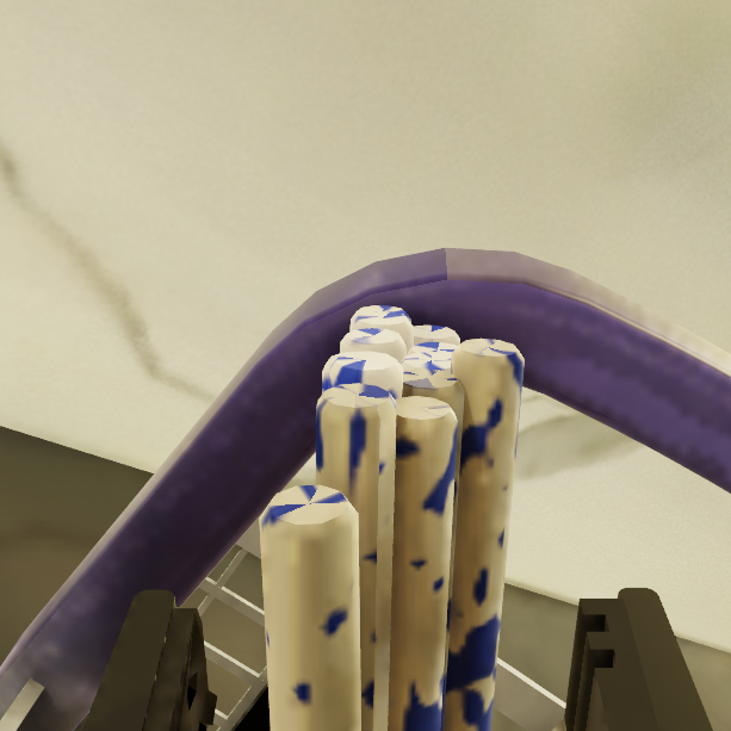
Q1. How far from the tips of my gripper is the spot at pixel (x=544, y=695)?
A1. 0.149m

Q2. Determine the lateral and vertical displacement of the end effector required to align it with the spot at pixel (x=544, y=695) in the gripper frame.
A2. 0.035m to the right, 0.113m down

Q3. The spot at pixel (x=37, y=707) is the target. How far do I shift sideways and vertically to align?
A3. 0.050m to the left, 0.041m down

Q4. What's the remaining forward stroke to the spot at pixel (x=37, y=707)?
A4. 0.028m

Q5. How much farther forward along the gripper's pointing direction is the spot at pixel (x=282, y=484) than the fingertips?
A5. 0.037m

